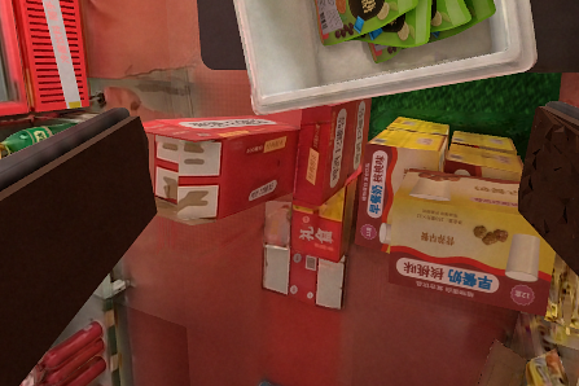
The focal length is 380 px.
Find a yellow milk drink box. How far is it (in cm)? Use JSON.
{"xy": [443, 222], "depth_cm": 67.3}
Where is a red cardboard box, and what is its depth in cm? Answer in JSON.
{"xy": [254, 150], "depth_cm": 81.3}
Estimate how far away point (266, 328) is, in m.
1.66
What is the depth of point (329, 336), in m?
1.53
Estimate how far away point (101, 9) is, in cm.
169.3
